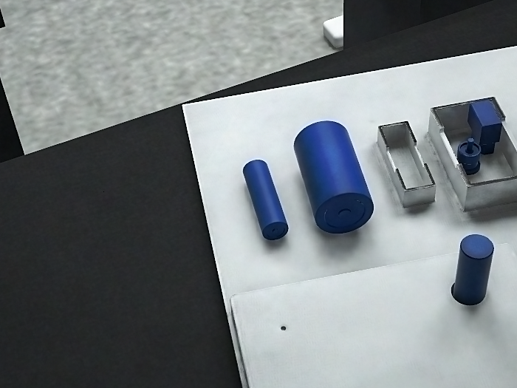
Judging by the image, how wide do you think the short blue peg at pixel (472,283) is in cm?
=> 1.5 cm
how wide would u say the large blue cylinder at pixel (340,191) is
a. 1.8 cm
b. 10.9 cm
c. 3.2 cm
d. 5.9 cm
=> c
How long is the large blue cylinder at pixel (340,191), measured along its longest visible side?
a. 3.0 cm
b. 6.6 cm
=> b
